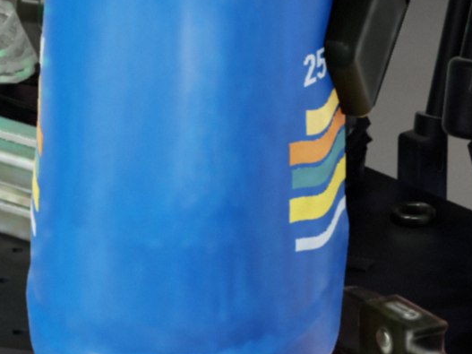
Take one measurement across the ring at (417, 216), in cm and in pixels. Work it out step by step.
True size ≈ 2.1 cm
Edges: (389, 215), (435, 215)
Apparent size = 435 − 389 = 46 px
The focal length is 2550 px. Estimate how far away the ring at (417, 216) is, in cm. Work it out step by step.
Depth = focal length × true size / apparent size = 2550 × 2.1 / 46 = 116.4 cm
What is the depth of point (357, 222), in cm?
120.3
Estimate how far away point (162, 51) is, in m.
0.38
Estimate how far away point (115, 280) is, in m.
0.39
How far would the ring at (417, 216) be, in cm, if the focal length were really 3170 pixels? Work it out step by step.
Depth = focal length × true size / apparent size = 3170 × 2.1 / 46 = 144.7 cm
